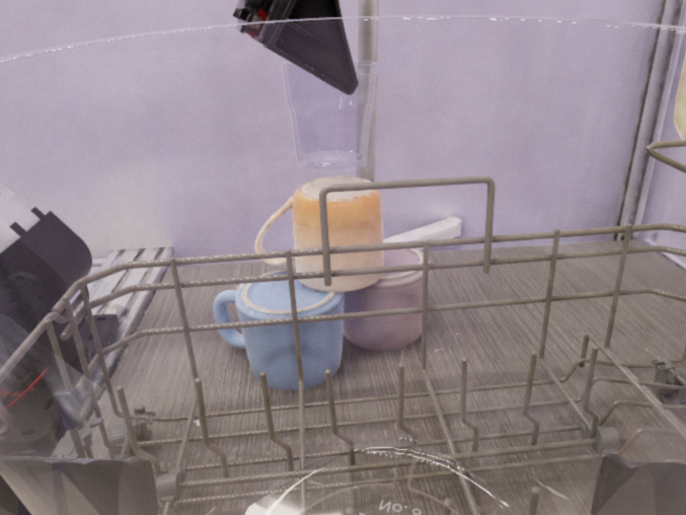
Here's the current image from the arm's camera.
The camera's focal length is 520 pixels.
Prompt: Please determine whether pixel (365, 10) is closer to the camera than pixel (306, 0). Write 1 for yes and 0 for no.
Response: 0

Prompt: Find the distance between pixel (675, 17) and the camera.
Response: About 70.1cm from the camera.

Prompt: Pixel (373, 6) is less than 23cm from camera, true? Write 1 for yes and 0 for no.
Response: 0

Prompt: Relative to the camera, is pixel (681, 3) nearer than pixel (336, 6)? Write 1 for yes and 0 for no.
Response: 0

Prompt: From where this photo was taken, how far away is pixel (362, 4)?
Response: Depth: 56.5cm.

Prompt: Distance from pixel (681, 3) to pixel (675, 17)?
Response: They're about 1.8cm apart.

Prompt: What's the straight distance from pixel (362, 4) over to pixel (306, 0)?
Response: They're about 20.8cm apart.

